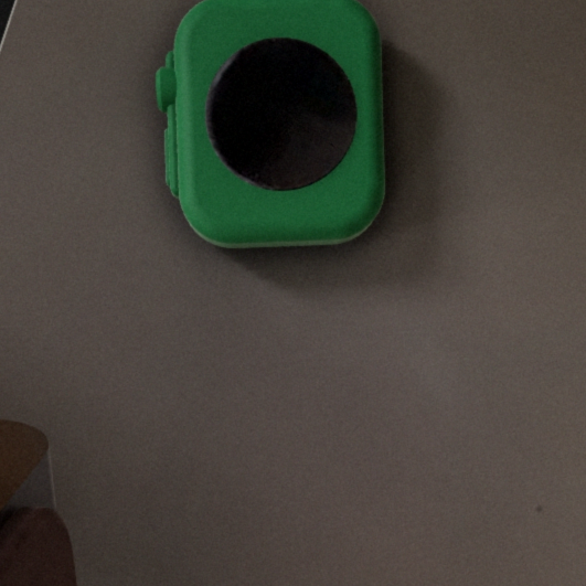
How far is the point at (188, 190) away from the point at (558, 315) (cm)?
7.7 cm.

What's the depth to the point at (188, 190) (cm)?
17.8 cm.

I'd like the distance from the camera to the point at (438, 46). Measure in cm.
19.4 cm.

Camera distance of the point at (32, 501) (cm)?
8.7 cm.

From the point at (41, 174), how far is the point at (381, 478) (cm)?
9.0 cm.

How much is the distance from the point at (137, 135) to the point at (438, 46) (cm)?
6.2 cm.

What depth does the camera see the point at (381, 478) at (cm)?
18.7 cm.

